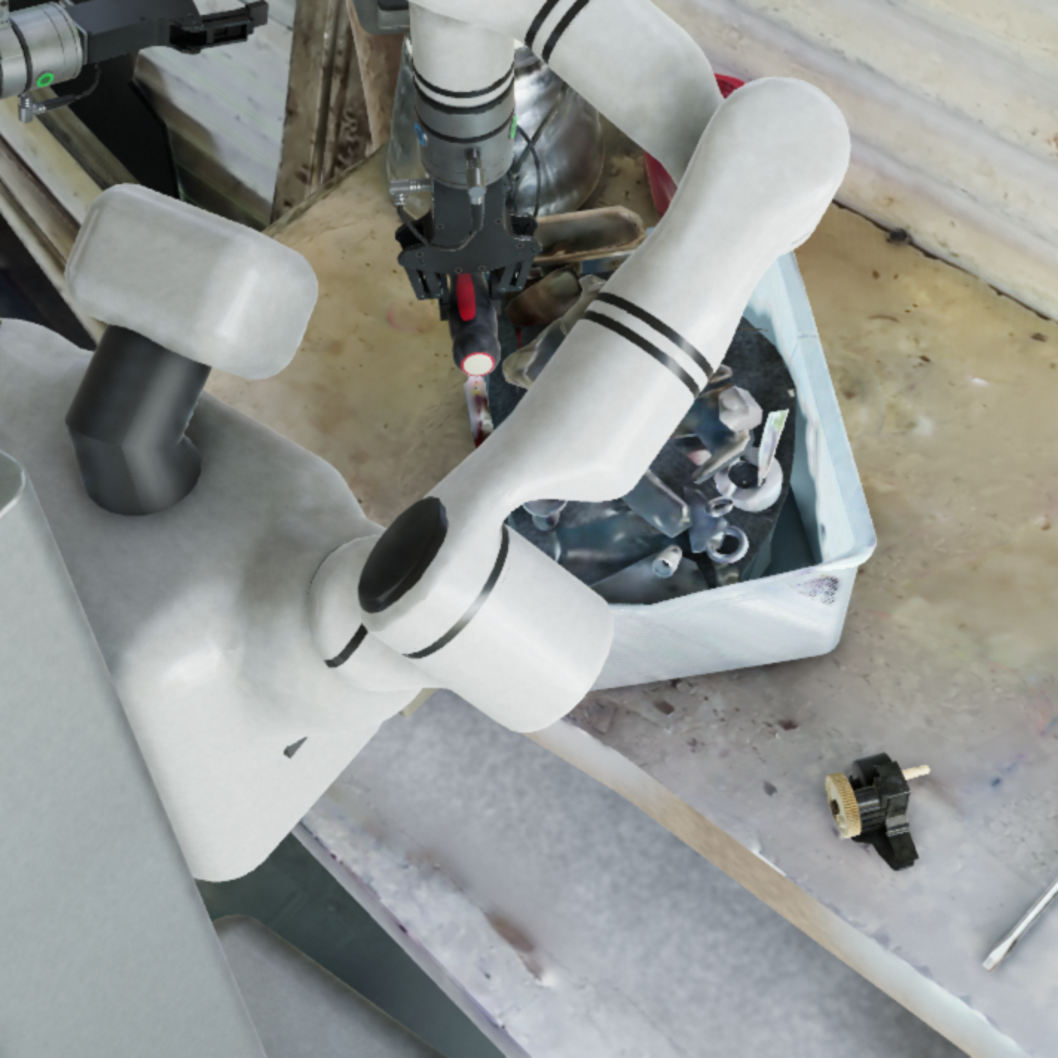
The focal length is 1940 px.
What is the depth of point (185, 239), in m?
1.00
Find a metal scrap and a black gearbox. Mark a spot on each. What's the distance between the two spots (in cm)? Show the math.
Metal scrap: at (724, 416), depth ≈ 134.4 cm
Black gearbox: at (875, 803), depth ≈ 126.3 cm
Difference across the image ≈ 26.9 cm
Depth difference = 134.4 - 126.3 = 8.1 cm
Distance = √(difference across the image² + depth difference²) = √(26.9² + 8.1²) = 28.1 cm
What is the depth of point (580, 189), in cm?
164.0
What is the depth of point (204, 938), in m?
1.21
